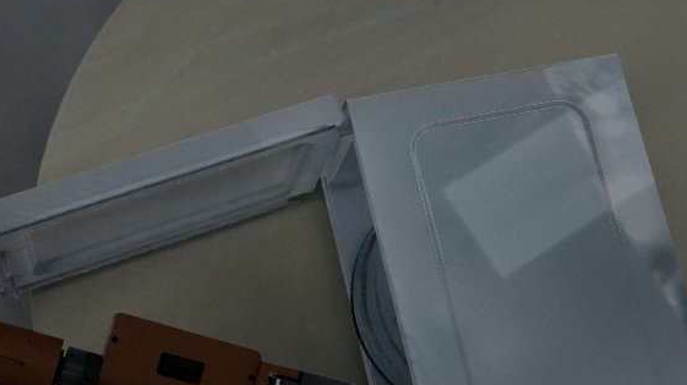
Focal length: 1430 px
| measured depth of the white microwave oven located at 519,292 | 4.3 feet |
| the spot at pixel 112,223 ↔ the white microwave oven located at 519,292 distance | 1.3 feet |
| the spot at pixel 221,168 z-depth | 4.4 feet |
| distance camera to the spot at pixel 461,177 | 4.4 feet |
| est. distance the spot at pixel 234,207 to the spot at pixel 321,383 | 1.2 feet |
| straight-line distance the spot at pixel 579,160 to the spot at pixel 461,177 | 0.4 feet |
